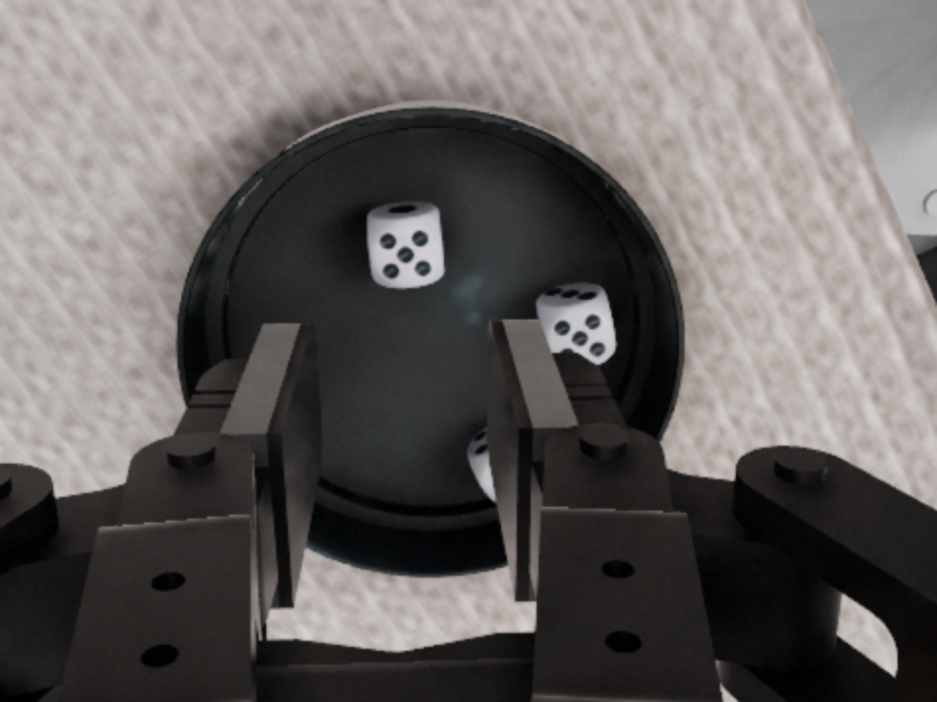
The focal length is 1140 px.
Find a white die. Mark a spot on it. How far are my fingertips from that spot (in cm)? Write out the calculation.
Where the fingertips would meet: at (403, 406), depth ≈ 15.3 cm
White die: at (391, 231), depth ≈ 17.7 cm
Forward = object depth − fingertip depth = 17.7 − 15.3 = 2.4 cm
Right of the fingertips ≈ -0.3 cm
Down from the fingertips ≈ -2.6 cm
Straight-line distance = √(forward² + right² + down²) = √(2.4² + (-0.3)² + (-2.6)²) = 3.6 cm
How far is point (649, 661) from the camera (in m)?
0.075
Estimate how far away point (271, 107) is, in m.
0.185
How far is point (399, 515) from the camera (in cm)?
20.6
